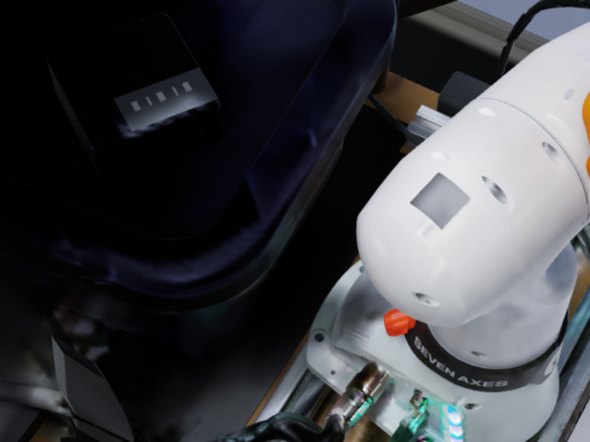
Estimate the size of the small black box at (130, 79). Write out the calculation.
Real span ≈ 12.5 cm
Edge pixels: (111, 29), (162, 161)
Apparent span = sqrt((162 - 111)^2 + (161 - 29)^2) = 142 px
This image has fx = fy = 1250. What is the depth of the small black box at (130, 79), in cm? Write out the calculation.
Distance from the camera = focal length * real span / apparent span = 1250 * 12.5 / 142 = 110.0 cm
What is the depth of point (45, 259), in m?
0.977
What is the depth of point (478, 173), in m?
0.745
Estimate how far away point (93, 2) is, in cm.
113.4
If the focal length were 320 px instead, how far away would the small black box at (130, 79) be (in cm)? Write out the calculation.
Distance from the camera = focal length * real span / apparent span = 320 * 12.5 / 142 = 28.2 cm
